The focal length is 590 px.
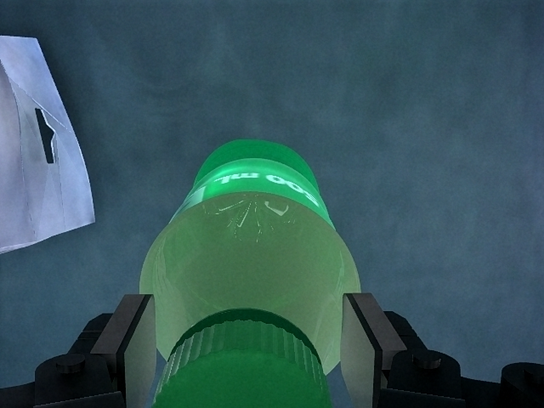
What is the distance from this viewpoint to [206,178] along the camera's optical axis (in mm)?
224

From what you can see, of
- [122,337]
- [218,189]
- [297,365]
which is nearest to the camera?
[297,365]

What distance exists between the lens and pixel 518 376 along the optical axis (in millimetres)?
103

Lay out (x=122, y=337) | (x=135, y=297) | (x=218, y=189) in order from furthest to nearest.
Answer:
(x=218, y=189) → (x=135, y=297) → (x=122, y=337)

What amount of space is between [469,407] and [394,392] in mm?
23

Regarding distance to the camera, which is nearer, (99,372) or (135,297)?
(99,372)

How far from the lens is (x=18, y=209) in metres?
0.28

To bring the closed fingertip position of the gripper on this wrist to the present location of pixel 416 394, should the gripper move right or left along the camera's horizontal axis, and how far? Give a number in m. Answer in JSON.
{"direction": "right", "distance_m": 0.027}

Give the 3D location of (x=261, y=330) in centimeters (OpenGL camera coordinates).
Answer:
(-0.2, -2.2, -10.5)

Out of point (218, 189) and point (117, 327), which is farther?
point (218, 189)

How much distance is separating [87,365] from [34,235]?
207 millimetres

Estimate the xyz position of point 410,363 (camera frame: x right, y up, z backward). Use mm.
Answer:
(25, -29, -108)

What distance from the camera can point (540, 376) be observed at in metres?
0.10

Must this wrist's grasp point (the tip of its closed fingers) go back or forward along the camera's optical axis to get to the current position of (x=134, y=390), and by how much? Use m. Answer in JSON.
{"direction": "back", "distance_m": 0.025}

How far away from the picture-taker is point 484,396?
0.348 ft

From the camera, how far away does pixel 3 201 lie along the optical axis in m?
0.27

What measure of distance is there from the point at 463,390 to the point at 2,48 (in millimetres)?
265

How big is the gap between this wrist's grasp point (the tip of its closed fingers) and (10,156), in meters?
0.18

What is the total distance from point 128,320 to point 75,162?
0.679ft

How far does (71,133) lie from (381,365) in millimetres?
251

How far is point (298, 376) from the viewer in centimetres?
9.7

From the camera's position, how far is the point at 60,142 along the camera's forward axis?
31.0 centimetres

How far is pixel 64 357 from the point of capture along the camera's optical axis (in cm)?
10.5

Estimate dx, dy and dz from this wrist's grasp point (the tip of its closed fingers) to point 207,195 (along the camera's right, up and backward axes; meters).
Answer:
(-0.014, 0.036, -0.031)

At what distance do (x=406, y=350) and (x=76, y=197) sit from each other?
0.795ft

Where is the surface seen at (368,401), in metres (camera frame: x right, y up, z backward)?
(0.020, -0.040, -0.121)

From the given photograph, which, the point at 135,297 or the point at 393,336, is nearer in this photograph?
the point at 393,336
